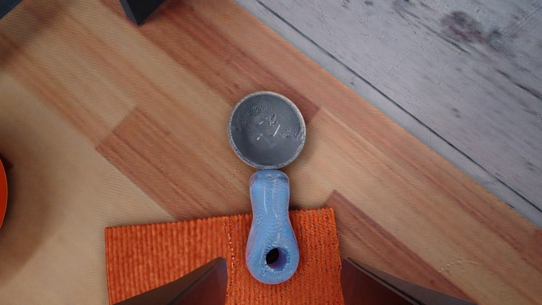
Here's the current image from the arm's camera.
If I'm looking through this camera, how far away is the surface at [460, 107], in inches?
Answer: 5.3 inches from the camera.
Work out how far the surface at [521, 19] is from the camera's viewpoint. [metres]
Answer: Roughly 0.092 metres.
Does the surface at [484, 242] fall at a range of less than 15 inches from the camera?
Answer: yes
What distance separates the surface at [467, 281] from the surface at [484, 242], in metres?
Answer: It's about 0.021 metres.
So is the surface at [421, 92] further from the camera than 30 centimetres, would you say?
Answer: no
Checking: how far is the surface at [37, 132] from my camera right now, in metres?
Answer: I'd estimate 0.169 metres.
